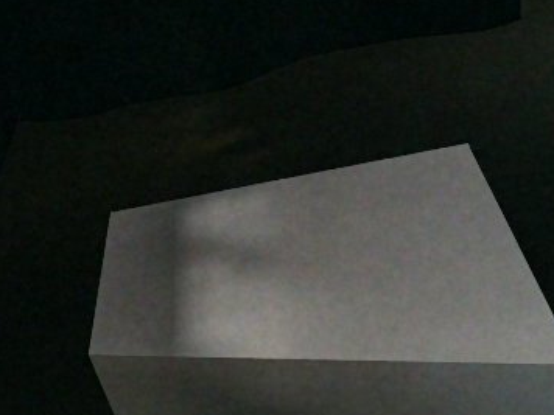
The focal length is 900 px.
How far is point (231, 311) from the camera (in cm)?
23.5
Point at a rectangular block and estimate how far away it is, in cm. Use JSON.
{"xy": [231, 286], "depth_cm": 24.4}
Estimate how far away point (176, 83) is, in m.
0.420
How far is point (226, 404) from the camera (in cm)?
23.2
